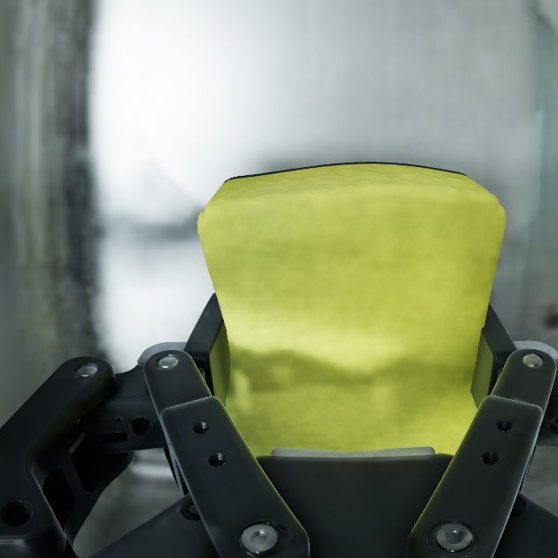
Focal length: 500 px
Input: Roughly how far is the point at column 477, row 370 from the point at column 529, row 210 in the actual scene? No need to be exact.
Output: 7 cm
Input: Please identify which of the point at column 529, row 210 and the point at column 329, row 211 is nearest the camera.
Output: The point at column 329, row 211
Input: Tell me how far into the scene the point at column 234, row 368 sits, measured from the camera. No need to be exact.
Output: 13 cm
